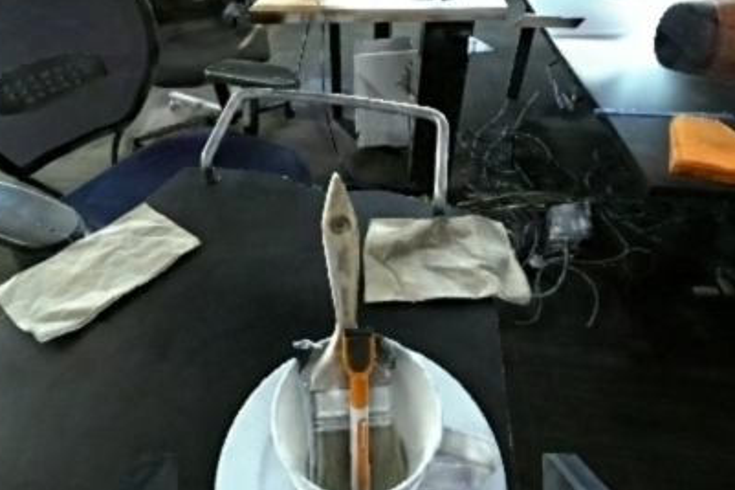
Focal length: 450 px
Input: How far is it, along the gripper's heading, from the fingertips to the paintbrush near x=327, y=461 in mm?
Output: 165 mm
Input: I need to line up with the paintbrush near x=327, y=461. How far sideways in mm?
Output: Left: 18 mm
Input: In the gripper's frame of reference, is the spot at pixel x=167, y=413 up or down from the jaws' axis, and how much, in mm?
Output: Down: 83 mm
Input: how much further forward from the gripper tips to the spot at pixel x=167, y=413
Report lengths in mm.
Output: 228 mm
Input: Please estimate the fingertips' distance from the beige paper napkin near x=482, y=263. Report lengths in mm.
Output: 352 mm
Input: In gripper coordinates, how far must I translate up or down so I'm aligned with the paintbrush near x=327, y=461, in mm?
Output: Down: 85 mm
